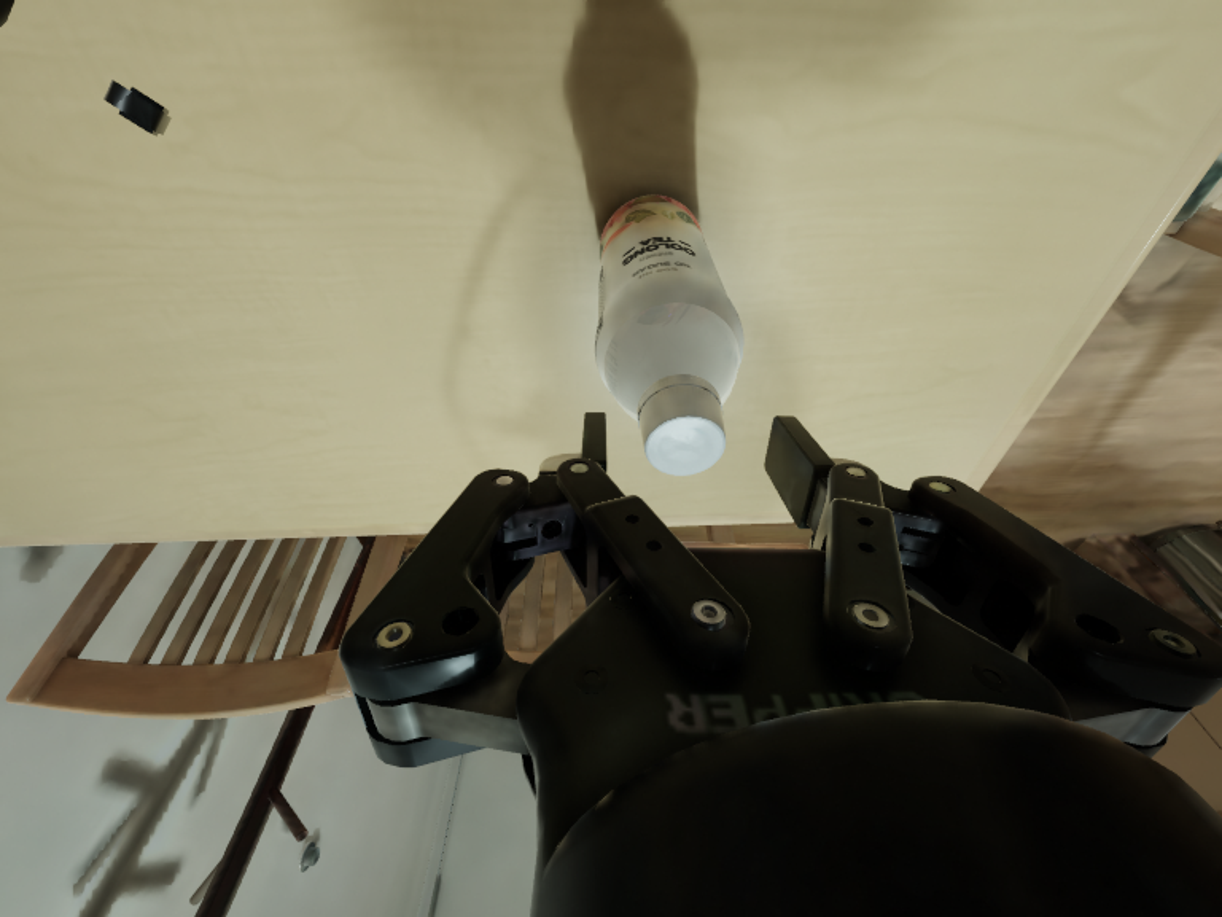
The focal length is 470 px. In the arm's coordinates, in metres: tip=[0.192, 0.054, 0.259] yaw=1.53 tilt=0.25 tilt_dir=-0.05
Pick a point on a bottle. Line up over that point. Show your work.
Bottle: at (653, 330)
Going straight down, the gripper lands at: (651, 245)
Gap right in the picture ~ -0.011 m
Gap up in the picture ~ 0.022 m, after correcting for the viewing angle (in raw pixels, the point is below the landing spot)
Picture right, in the arm's axes = (cos(yaw), sin(yaw)) = (cos(1.53), sin(1.53)) = (0.041, 0.999)
Picture up, in the arm's axes = (-sin(yaw), cos(yaw)) = (-0.999, 0.041)
Move = gap right * picture right + gap up * picture up = -0.011 * (0.041, 0.999) + 0.022 * (-0.999, 0.041) = (-0.022, -0.010) m
Target = tip + move = (0.192, 0.054) + (-0.022, -0.010) = (0.170, 0.044) m
Length of the move = sqrt((-0.022)**2 + (-0.010)**2) = 0.024 m
Lined up to begin with (within 0.02 m)? 0.024 >= 0.02, so no
